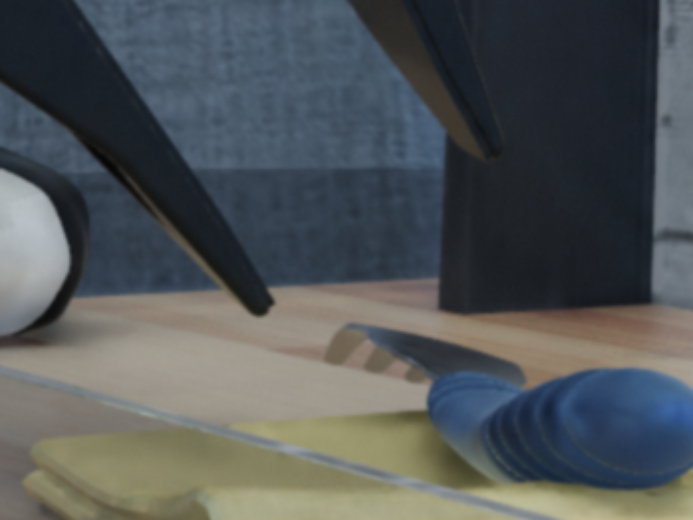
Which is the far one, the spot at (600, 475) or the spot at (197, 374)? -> The more distant is the spot at (197, 374).
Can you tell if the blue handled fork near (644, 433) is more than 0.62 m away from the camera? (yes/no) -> no
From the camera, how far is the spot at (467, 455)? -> Estimated at 0.46 m.
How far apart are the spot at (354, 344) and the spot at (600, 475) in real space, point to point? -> About 0.11 m.
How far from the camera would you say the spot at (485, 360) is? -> The spot at (485, 360) sits about 0.52 m away.
